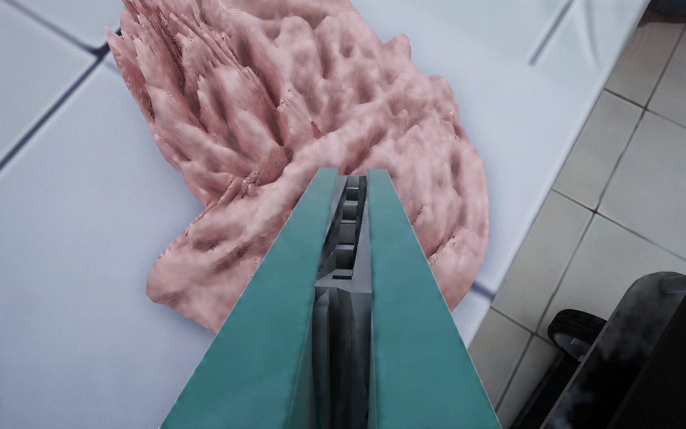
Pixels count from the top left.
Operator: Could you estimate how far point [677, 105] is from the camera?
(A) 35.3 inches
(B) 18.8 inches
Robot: A
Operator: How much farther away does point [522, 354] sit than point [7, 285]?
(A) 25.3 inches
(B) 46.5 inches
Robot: A
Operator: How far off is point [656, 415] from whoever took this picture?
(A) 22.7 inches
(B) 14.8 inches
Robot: B
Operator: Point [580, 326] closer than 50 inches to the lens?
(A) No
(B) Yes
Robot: B
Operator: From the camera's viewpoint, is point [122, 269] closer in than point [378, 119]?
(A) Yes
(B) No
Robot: B
